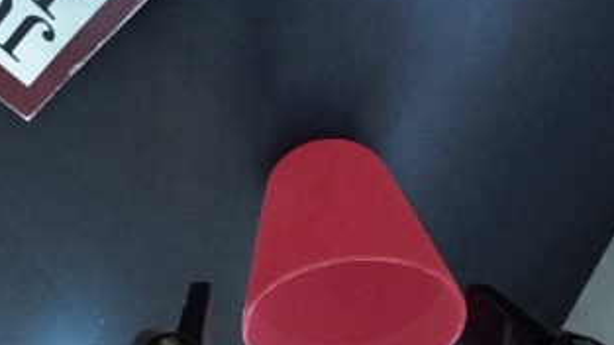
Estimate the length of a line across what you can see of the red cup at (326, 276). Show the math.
Real span: about 7.2 cm
Edge pixels: (241, 328), (419, 221)
Span in the image = sqrt((419 - 241)^2 + (328 - 221)^2) = 208 px
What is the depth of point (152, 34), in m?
0.176
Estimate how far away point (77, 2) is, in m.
0.143
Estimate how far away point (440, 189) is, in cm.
22.3
